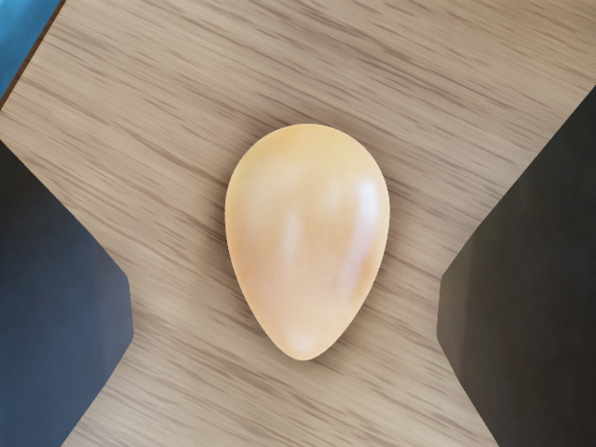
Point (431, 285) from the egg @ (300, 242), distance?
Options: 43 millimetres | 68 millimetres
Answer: 43 millimetres
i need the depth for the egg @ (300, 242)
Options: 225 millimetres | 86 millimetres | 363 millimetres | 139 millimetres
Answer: 86 millimetres
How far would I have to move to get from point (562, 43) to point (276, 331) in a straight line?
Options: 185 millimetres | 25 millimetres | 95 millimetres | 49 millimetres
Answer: 95 millimetres
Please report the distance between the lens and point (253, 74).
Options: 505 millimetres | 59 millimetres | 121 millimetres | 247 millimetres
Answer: 121 millimetres
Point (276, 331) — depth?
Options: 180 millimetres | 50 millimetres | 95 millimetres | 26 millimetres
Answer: 95 millimetres
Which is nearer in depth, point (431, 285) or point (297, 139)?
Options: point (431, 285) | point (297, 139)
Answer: point (297, 139)
